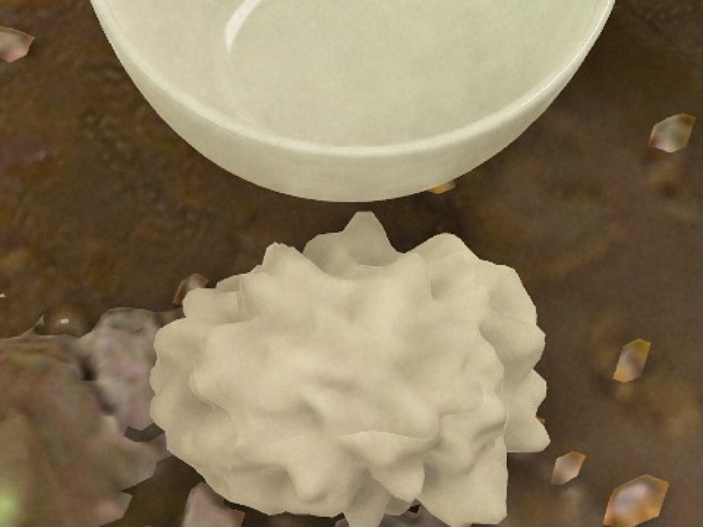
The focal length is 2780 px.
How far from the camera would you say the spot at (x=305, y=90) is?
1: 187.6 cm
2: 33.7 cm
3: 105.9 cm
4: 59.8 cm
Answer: 4
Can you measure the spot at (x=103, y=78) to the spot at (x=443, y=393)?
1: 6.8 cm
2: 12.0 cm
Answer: 2
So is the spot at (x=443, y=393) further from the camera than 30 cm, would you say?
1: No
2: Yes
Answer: 2
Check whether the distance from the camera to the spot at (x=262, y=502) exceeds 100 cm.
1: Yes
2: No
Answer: 2
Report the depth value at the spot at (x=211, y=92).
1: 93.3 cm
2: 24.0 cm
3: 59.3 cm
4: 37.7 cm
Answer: 3
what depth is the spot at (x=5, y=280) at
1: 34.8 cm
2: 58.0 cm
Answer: 2
